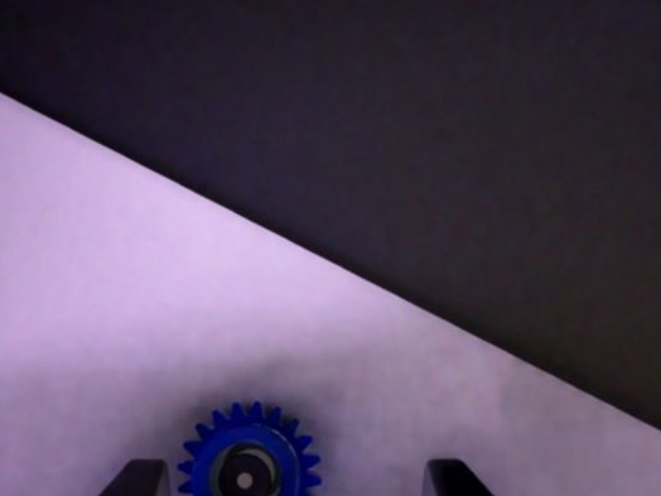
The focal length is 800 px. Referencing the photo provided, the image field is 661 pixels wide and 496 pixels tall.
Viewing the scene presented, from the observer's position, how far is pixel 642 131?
0.500 feet

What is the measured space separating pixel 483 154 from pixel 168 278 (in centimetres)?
6.2

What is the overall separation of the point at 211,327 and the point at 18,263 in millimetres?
36

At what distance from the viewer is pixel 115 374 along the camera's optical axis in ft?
0.44

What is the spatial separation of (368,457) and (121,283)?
52mm

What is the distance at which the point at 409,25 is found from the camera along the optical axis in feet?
0.51

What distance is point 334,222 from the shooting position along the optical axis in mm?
148

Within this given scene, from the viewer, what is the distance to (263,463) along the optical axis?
115 millimetres

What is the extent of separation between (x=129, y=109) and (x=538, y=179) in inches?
3.02

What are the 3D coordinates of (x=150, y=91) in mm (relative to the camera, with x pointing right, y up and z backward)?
(-34, 29, -150)

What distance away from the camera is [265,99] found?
5.94 inches

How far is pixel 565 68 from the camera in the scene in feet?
0.51

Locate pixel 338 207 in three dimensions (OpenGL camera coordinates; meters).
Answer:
(0.001, 0.007, -0.148)

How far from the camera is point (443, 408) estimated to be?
13.6cm

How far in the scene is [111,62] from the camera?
0.15 meters

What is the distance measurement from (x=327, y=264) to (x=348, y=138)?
2.5 centimetres

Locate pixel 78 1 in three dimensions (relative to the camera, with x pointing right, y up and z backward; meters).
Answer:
(-0.048, 0.046, -0.152)

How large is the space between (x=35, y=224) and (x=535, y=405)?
0.303 feet
